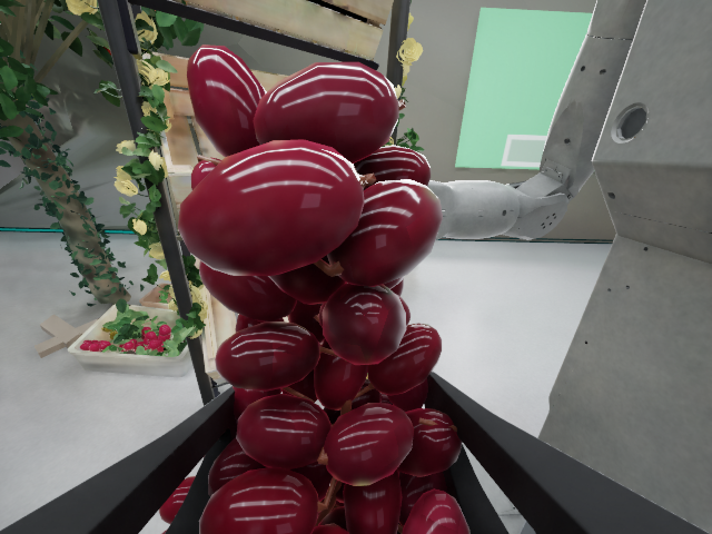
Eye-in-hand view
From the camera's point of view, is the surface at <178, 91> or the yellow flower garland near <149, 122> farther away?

Looks like the surface at <178, 91>.

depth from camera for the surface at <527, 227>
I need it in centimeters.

I'd estimate 53.3 cm.

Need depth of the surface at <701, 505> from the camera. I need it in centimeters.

About 23.6 cm from the camera.

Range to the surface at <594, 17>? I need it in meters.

It's about 0.385 m away.

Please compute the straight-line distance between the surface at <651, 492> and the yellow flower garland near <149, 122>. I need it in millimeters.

~790 mm

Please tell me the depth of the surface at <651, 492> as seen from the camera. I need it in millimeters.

The surface at <651, 492> sits about 274 mm away.

